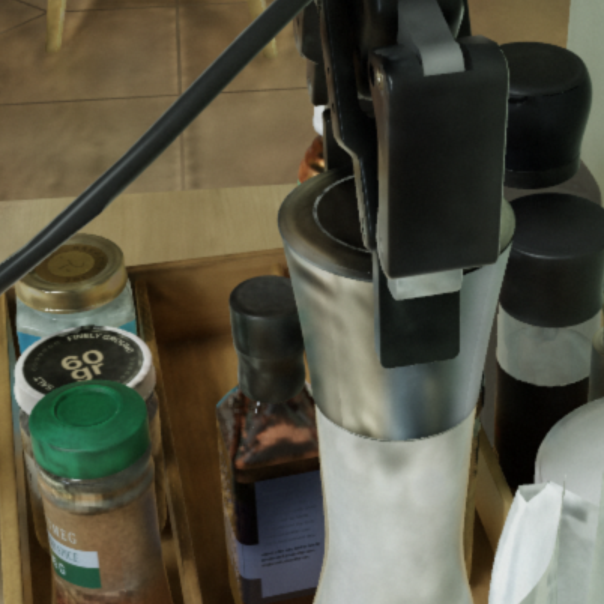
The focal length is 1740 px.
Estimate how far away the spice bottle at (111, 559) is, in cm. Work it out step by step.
Actual size: about 4.0 cm
Endpoints: (51, 568), (162, 552)
Size in the image = sqrt((162 - 51)^2 + (568 - 552)^2) = 112 px
Distance = focal length * actual size / size in the image = 1740 * 4.0 / 112 = 62.1 cm
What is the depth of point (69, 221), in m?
0.278
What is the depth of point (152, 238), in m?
0.935
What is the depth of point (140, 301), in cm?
80.3
